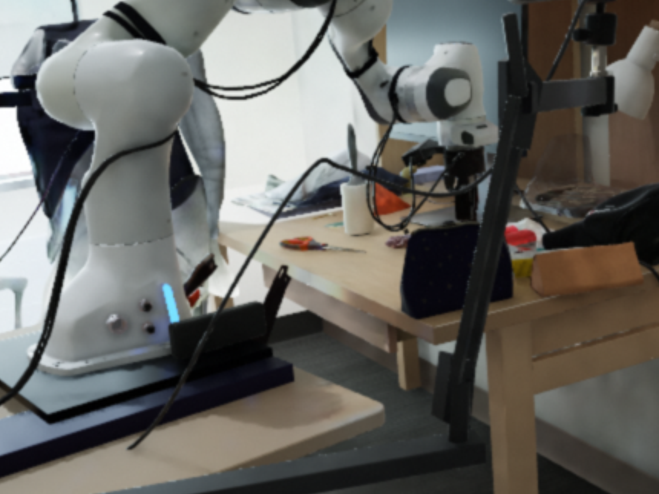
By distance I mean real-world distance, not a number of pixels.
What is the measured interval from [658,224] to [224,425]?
877 mm

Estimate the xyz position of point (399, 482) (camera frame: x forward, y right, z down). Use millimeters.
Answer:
(2560, 187, 629)

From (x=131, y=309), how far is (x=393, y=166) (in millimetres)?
1567

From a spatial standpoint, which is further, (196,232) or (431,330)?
(196,232)

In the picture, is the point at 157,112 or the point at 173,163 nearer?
the point at 157,112

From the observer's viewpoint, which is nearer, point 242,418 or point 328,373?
point 242,418

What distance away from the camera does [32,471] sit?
1.003 m

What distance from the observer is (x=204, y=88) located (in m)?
1.332

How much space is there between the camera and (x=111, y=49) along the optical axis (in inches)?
45.62

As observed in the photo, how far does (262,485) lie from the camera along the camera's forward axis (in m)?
0.802

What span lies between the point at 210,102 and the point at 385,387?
1.411 m

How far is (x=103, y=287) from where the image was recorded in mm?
1208

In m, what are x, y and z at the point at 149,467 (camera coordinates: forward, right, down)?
(0.993, -0.187, 0.228)

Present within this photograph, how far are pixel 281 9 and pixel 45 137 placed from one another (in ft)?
3.662

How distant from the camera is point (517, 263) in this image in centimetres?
160.9

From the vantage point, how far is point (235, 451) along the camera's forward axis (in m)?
1.015

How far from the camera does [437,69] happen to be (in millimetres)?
1639
